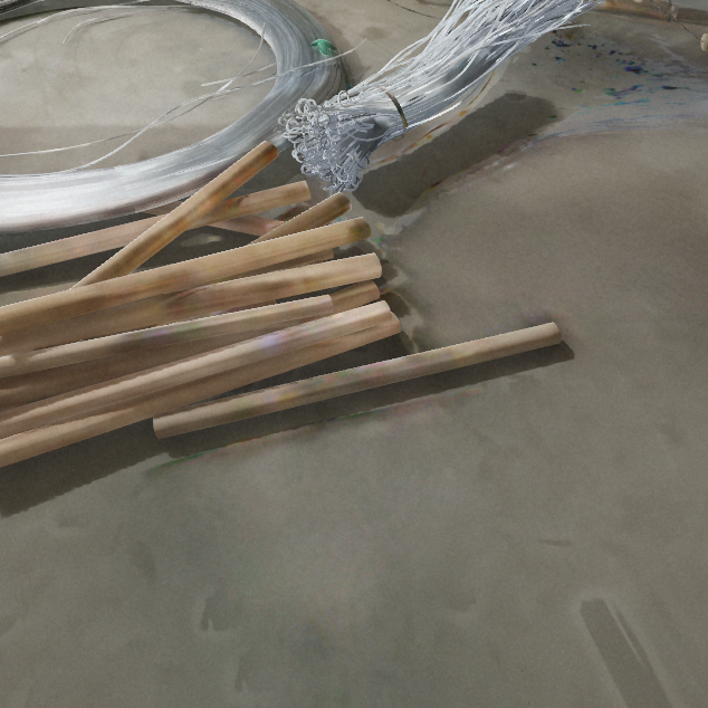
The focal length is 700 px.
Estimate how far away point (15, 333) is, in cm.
36.4
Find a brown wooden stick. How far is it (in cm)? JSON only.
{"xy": [233, 405], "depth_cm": 37.3}
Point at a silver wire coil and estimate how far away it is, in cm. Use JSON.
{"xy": [308, 45], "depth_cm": 60.3}
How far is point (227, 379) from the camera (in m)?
0.380
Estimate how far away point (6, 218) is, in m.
0.441
